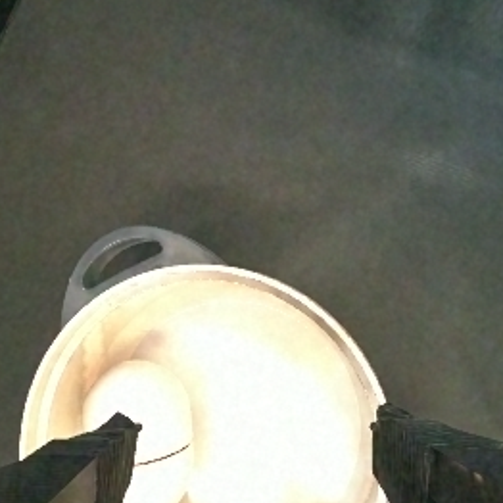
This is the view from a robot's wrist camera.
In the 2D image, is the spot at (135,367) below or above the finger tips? Above
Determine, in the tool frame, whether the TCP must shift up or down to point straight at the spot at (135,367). Down
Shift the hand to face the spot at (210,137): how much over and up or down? 1.2 cm to the left, 3.6 cm up
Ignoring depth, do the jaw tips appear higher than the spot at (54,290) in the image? No
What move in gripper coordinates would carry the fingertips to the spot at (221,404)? 0.7 cm to the left, 5.8 cm down, 10.1 cm forward
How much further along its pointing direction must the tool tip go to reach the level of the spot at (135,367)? About 8.8 cm
